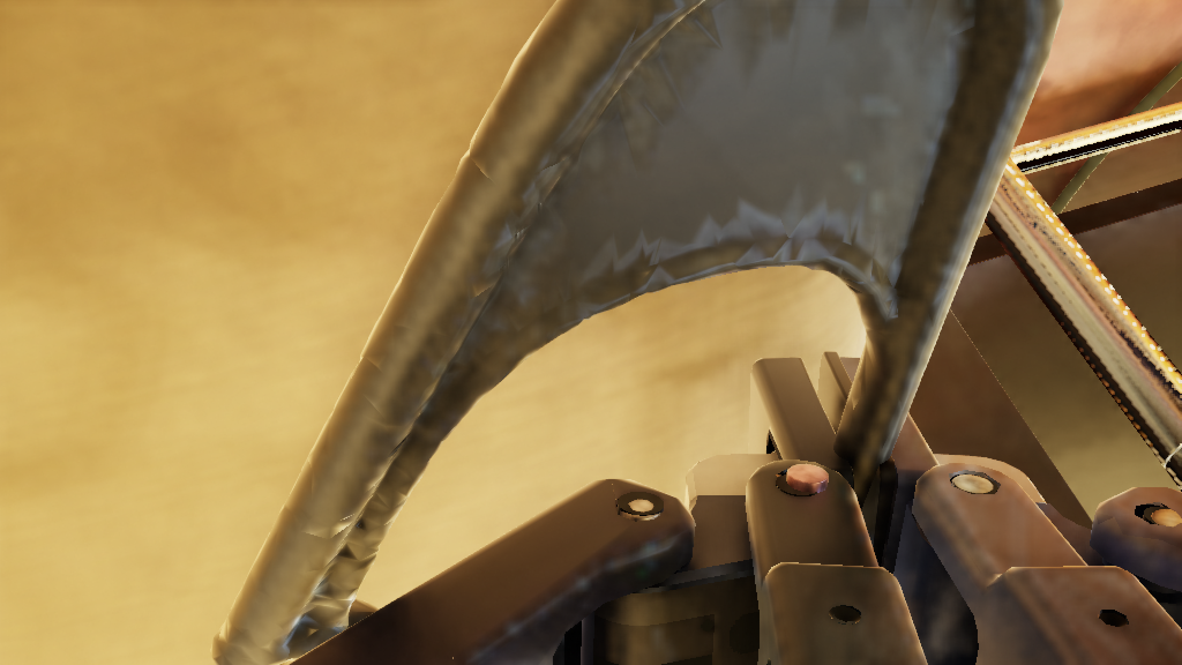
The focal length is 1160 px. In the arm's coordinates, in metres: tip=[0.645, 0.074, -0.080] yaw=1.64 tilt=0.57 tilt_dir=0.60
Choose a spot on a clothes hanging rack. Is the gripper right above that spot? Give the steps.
Clothes hanging rack: at (1160, 410)
Spot straight below the gripper: (778, 357)
Error right in the picture ≈ 0.201 m
Error up in the picture ≈ -0.180 m
Picture right, in the arm's axes = (cos(yaw), sin(yaw)) = (cos(1.64), sin(1.64)) = (-0.069, 0.998)
Picture up, in the arm's axes = (-sin(yaw), cos(yaw)) = (-0.998, -0.069)
Move = error right · picture right + error up · picture up = 0.201 · (-0.069, 0.998) + (-0.180) · (-0.998, -0.069) = (0.166, 0.213) m
Goal = tip + move = (0.645, 0.074) + (0.166, 0.213) = (0.811, 0.287) m
Distance to move = √(0.166² + 0.213²) = 0.270 m
Lined up (within 0.02 m)? 0.270 ≥ 0.02, so no
